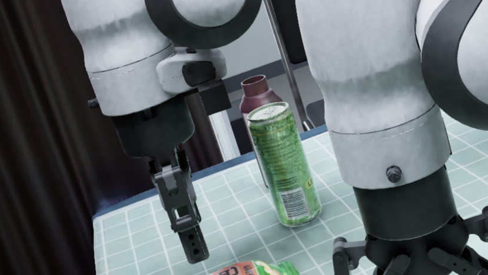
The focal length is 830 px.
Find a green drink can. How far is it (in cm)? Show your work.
Pixel: (277, 125)
Edge pixels: (265, 104), (304, 224)
Size in pixels = sqrt((304 - 265)^2 + (224 - 104)^2) = 126 px
Actual size ≈ 15.5 cm
Distance = focal length * actual size / size in pixels = 830 * 15.5 / 126 = 102.1 cm
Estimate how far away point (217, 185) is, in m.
1.237
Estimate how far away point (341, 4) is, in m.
0.584
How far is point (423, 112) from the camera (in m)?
0.610
